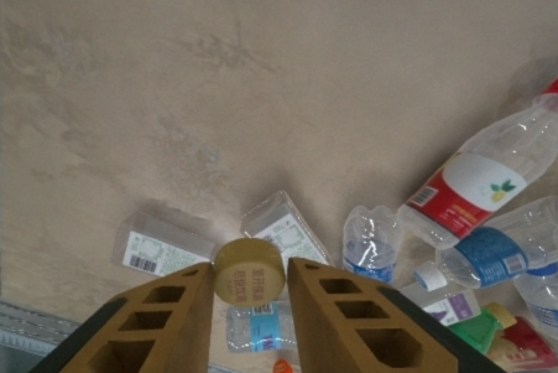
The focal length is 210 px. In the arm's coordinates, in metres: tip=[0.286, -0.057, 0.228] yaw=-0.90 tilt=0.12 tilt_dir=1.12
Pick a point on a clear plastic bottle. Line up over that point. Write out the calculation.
Clear plastic bottle: at (479, 187)
Going straight down, the gripper lands at: (251, 173)
Error right in the image ~ 0.206 m
Error up in the image ~ -0.001 m
Image right, in the arm's axes = (cos(yaw), sin(yaw)) = (cos(-0.90), sin(-0.90)) = (0.622, -0.783)
Image up, in the arm's axes = (-sin(yaw), cos(yaw)) = (0.783, 0.622)
Move = error right * image right + error up * image up = 0.206 * (0.622, -0.783) + (-0.001) * (0.783, 0.622) = (0.127, -0.162) m
New position = tip + move = (0.286, -0.057) + (0.127, -0.162) = (0.413, -0.219) m
Distance to move = sqrt(0.127**2 + (-0.162)**2) = 0.206 m
Already lined up (within 0.02 m)? 0.206 >= 0.02, so no
